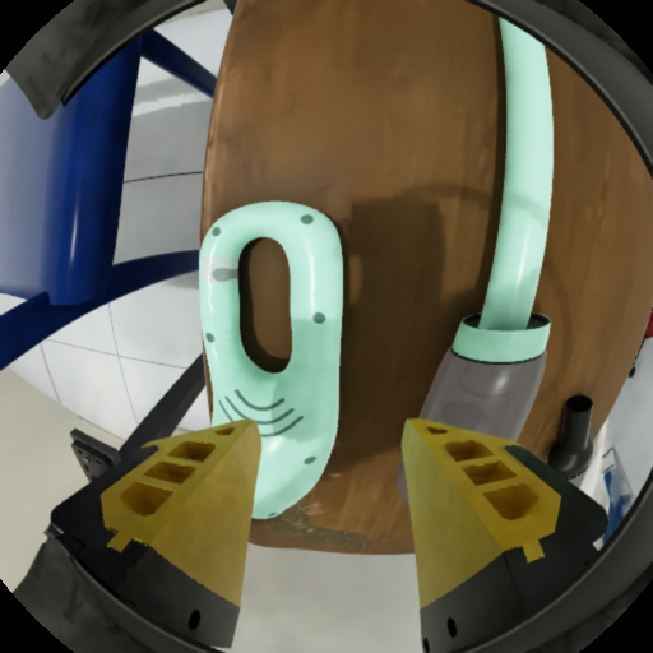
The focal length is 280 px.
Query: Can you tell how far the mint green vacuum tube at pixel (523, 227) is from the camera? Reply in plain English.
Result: 0.125 m from the camera.
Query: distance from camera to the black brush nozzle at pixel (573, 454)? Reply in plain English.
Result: 0.202 m from the camera.
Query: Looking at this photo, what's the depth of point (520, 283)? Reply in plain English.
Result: Estimated at 0.133 m.
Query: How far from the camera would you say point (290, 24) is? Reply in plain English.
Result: 0.117 m.
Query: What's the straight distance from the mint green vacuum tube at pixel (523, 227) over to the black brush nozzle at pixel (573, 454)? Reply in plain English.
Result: Somewhere around 0.260 m.
